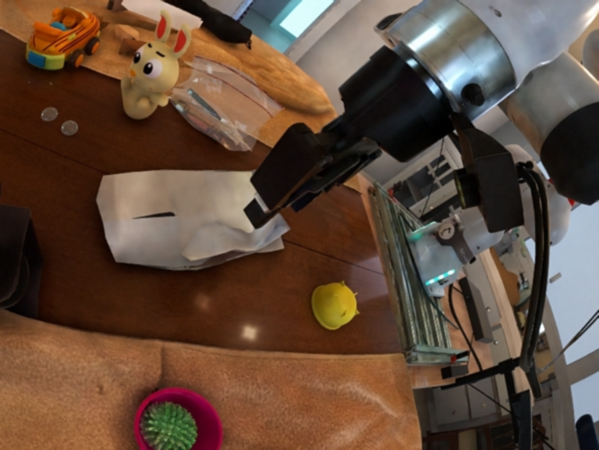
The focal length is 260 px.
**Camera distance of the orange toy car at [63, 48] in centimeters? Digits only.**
16.9

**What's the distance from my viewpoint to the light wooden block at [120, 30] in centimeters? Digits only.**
26.9

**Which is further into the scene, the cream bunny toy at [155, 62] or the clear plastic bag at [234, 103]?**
clear plastic bag

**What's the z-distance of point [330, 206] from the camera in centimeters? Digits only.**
45.7

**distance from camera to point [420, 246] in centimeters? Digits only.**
56.6

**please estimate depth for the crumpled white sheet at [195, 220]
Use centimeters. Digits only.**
22.9

